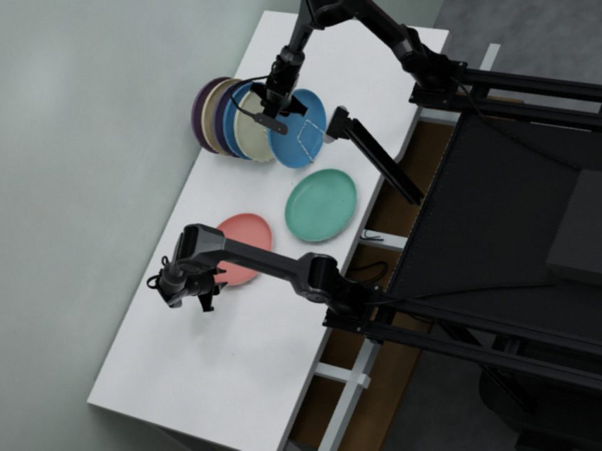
How long would a straight line from the green plate seen at (310,214) to point (564,296) be, in metres?
Answer: ~0.78m
Which one is deeper in the image, point (564,296) or point (114,182)?
Answer: Point (114,182)
Find out if point (423,3) is farther than 2m from the camera
Answer yes or no.
Answer: Yes
Checking: how far is the green plate seen at (310,214) from my camera right now, in metres?
Answer: ~4.04m
please estimate depth for point (275,390)
I need it in metres.
Answer: ~3.85m
